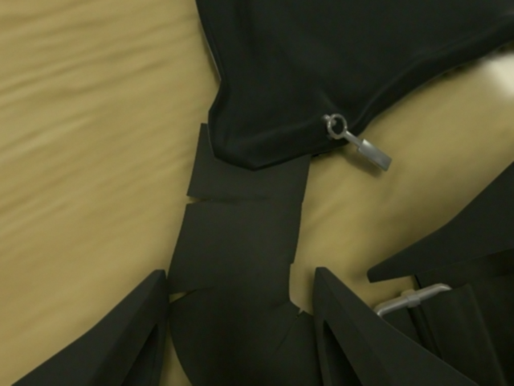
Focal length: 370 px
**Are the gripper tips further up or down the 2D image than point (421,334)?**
up

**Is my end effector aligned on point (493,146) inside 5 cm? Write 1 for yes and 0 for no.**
0

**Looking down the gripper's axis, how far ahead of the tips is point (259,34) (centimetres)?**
6.3 cm

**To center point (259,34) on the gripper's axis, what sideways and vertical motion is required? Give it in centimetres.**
0.8 cm right, 6.1 cm up

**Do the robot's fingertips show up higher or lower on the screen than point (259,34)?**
lower

